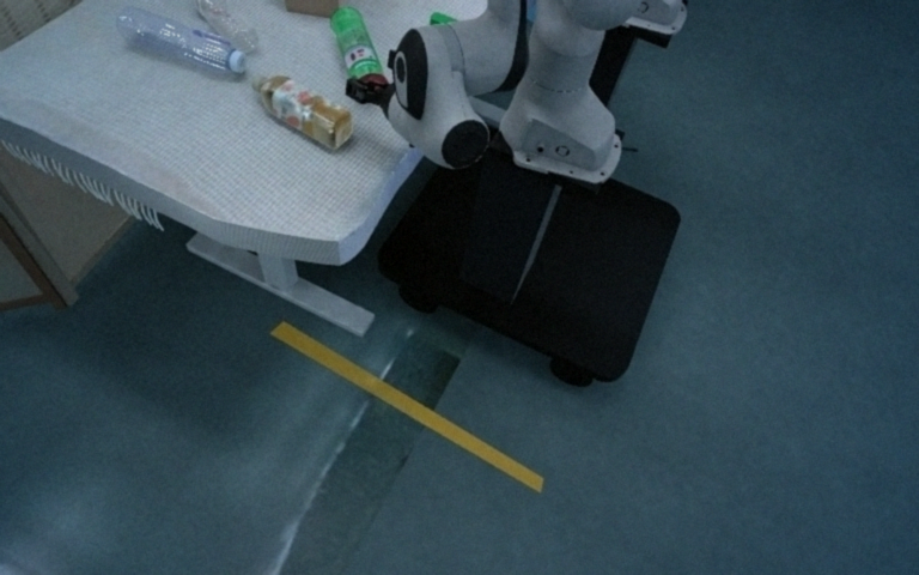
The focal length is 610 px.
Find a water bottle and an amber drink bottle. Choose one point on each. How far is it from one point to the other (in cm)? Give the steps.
Water bottle: pixel (206, 46), depth: about 106.7 cm
Amber drink bottle: pixel (326, 119), depth: about 100.3 cm
Gap in the image plane: about 26.8 cm
Depth gap = 106.7 - 100.3 = 6.4 cm
Distance = sqrt(gap in the image plane^2 + depth gap^2) = sqrt(26.8^2 + 6.4^2) = 27.6 cm
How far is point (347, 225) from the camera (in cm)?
96.2
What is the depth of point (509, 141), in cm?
107.0
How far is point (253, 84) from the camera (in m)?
1.06
